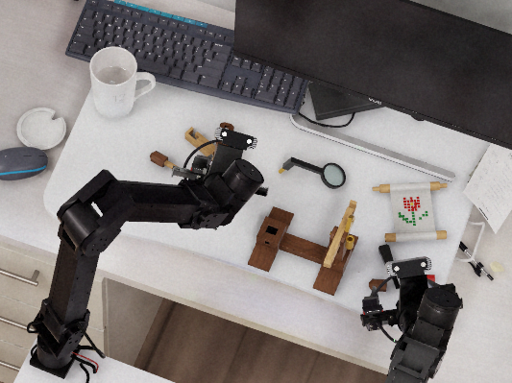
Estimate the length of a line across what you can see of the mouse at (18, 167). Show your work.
True size ≈ 6.0 cm
Edge pixels: (16, 147), (20, 179)
Apparent size = √((20 − 16)² + (179 − 147)²) = 32 px
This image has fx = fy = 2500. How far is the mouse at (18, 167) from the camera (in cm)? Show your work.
Depth = focal length × true size / apparent size = 2500 × 6.0 / 32 = 468.8 cm
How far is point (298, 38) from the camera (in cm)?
437.8
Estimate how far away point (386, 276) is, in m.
4.371
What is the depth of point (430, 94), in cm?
436.6
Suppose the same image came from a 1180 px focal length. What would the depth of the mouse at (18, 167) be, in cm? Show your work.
Depth = focal length × true size / apparent size = 1180 × 6.0 / 32 = 221.2 cm
